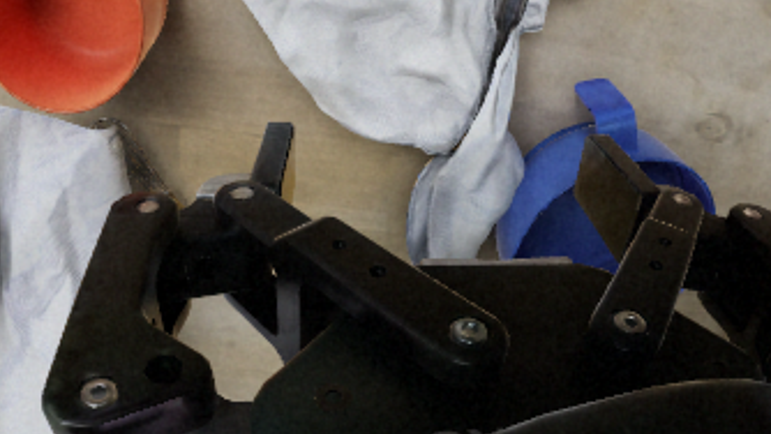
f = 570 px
[request] From the wrist camera view, how far is the orange bowl @ (45, 12) from the fingertips (cm)? No need to be exact.
[reply] approximately 18 cm
[request] Side offset from my fingertips to the spot at (483, 215) (cm)? No need to be exact.
[reply] 3 cm to the right
[request] Looking through the gripper camera, what's the vertical distance between the gripper's aim line and the spot at (483, 215) (cm)? No need to be exact.
[reply] 6 cm down
[request] How far forward, along the gripper's axis, is the spot at (483, 215) from the tips of the jaws (cm)? No need to be exact.
[reply] approximately 5 cm
